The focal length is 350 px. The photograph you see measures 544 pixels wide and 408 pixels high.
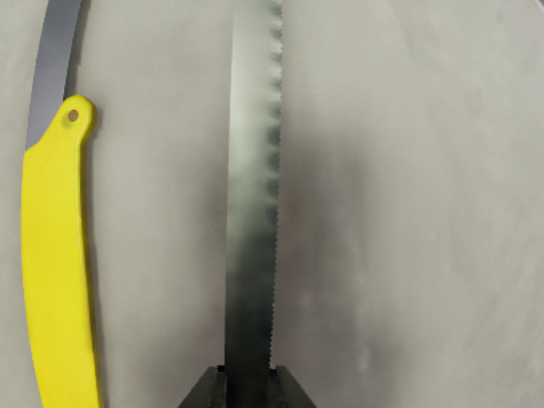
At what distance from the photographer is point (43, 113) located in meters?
0.10

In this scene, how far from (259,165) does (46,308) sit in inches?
3.71

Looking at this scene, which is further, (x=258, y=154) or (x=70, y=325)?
(x=70, y=325)

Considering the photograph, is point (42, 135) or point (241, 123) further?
point (42, 135)

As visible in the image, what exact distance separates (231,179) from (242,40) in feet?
0.11

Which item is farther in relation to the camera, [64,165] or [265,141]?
[64,165]

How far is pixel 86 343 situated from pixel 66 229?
4.1 cm

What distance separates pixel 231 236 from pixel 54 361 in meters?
0.09

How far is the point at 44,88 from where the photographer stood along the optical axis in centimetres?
9.8

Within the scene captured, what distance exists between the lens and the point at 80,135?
0.10 m

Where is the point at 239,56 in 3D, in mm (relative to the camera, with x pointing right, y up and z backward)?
(-7, 33, -73)

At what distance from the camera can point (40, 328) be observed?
0.334 ft

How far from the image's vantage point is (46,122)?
0.10m

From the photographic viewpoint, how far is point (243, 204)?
3.02 inches

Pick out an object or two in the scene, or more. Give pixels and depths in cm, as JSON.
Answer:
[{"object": "grey metal saw blade", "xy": [261, 100], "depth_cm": 7.5}]

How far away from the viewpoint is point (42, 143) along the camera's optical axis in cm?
9.8

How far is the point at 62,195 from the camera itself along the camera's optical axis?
0.10 meters

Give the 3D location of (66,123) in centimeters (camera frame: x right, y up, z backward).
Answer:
(-6.8, 2.6, -9.8)
